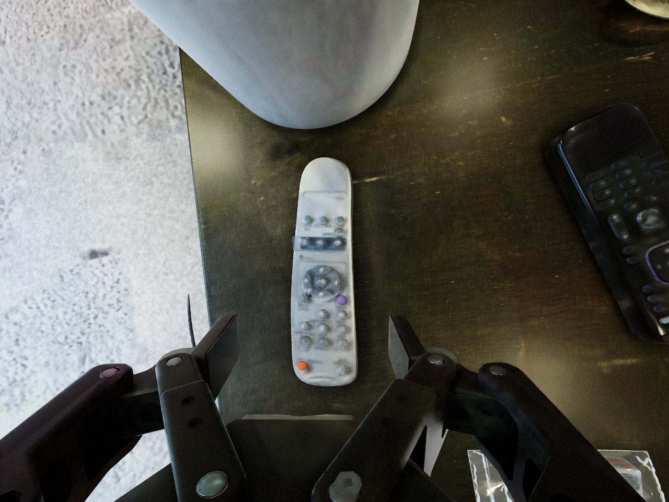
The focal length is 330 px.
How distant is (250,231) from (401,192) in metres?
0.125

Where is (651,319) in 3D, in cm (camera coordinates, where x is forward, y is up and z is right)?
(20.9, -4.4, 20.3)

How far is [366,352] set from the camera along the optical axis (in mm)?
250

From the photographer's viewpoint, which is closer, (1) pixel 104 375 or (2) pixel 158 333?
(1) pixel 104 375

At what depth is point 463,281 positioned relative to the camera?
0.795 feet

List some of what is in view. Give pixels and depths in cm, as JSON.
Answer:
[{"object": "white remote control", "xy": [313, 354], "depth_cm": 23.8}]

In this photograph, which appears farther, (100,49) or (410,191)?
(100,49)

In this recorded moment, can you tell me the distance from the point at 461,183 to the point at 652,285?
13.4 centimetres

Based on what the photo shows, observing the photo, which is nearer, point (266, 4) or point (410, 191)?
point (266, 4)

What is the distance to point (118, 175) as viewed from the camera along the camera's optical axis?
727mm

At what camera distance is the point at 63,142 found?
75.3 centimetres

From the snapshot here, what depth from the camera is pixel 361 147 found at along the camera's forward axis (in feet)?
0.849

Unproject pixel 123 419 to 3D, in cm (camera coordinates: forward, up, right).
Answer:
(10.2, -5.2, -6.6)

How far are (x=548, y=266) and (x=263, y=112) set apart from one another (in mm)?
235

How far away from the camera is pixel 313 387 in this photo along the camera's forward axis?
0.834 feet

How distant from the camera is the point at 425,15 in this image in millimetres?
257

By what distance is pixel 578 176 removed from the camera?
0.220 meters

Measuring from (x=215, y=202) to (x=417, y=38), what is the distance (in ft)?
0.684
